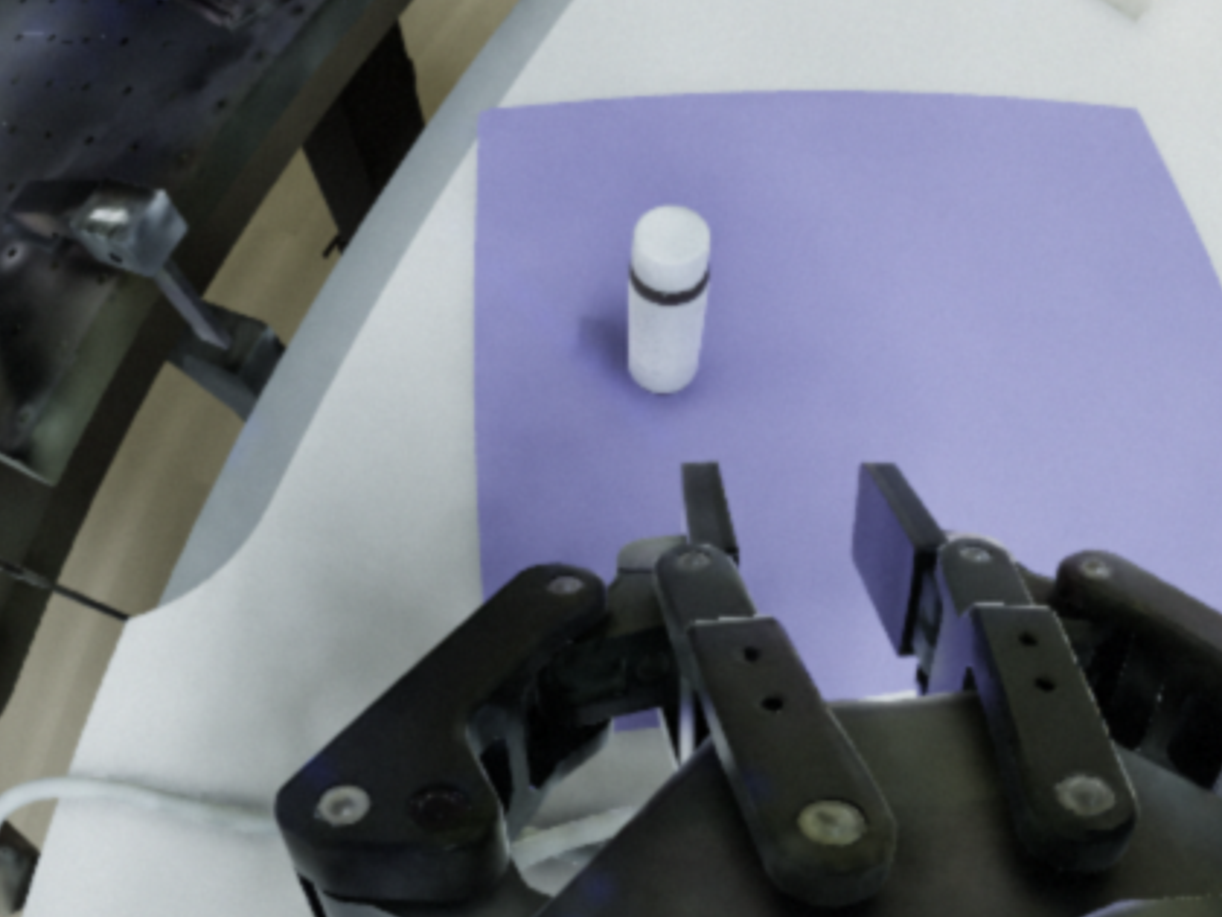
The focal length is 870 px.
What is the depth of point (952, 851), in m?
0.076
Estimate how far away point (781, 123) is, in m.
0.346
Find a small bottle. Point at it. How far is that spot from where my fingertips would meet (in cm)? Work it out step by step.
Where the fingertips would meet: pixel (785, 507), depth ≈ 17.1 cm
Small bottle: pixel (659, 286), depth ≈ 23.7 cm
Ahead = object depth - fingertip depth = 23.7 - 17.1 = 6.6 cm
Right of the fingertips ≈ -2.6 cm
Down from the fingertips ≈ -6.2 cm
Distance = √(ahead² + right² + down²) = √(6.6² + (-2.6)² + (-6.2)²) = 9.4 cm
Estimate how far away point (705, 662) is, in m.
0.095
